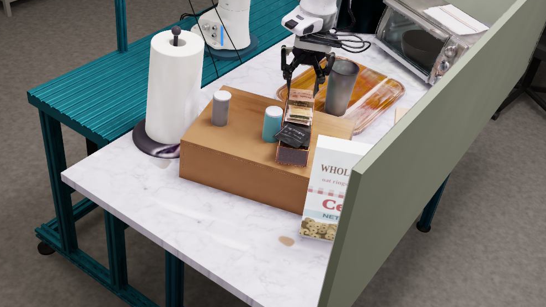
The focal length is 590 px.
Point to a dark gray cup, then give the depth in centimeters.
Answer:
[341,92], 177.9 centimeters

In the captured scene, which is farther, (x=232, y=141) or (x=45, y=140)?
(x=45, y=140)

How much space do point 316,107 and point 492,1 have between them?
91.7 cm

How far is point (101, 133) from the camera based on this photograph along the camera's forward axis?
170.1cm

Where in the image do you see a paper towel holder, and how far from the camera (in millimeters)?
(151, 149), 1628 millimeters

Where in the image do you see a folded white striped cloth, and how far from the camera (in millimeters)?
(467, 27), 2000 millimeters

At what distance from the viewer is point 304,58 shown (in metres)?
1.486

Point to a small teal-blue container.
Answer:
(270, 128)

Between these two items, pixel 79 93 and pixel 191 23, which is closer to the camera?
pixel 79 93

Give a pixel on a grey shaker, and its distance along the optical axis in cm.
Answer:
(221,108), 151.7 cm

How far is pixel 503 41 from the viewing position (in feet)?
5.131

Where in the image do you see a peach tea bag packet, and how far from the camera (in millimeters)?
[304,96], 1555 millimeters

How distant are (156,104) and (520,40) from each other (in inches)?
44.72

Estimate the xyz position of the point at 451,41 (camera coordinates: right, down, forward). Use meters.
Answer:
(0.583, -0.366, 1.936)

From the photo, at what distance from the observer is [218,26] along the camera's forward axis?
2.072m

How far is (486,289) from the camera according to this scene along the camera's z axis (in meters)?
2.515

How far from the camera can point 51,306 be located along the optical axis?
222.2cm

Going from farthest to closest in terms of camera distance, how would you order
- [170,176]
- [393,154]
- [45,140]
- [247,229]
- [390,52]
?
1. [390,52]
2. [45,140]
3. [170,176]
4. [247,229]
5. [393,154]

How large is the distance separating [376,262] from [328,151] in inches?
12.57

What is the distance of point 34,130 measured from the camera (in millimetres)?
3010

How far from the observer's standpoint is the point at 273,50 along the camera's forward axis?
7.099 ft

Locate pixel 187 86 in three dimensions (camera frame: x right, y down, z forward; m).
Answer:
(-0.223, -0.176, 1.551)

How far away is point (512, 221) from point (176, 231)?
2.006 metres
